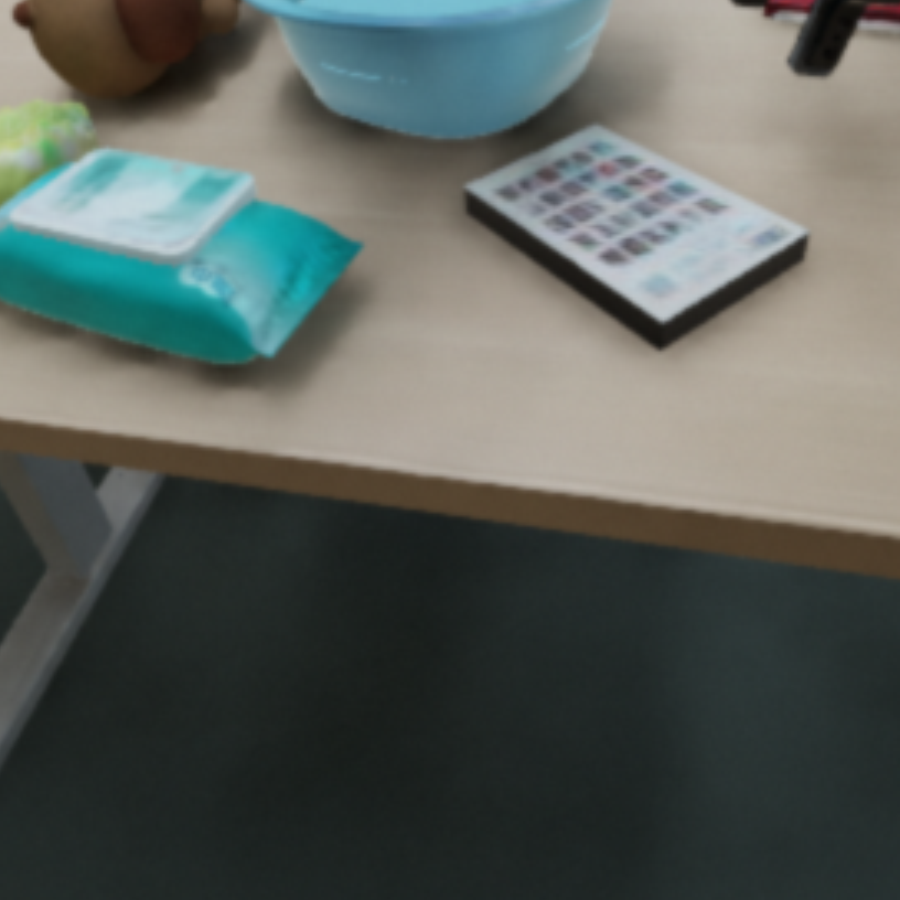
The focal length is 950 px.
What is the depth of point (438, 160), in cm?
56.7
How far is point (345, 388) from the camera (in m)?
0.426
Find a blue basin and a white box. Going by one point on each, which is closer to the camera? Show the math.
Blue basin: at (415, 47), depth ≈ 52.2 cm
White box: at (600, 226), depth ≈ 47.0 cm
Comparison: 47.0 < 52.2
Closer to the camera: white box
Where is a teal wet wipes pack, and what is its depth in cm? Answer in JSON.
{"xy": [180, 239], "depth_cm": 42.5}
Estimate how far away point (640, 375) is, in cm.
41.3
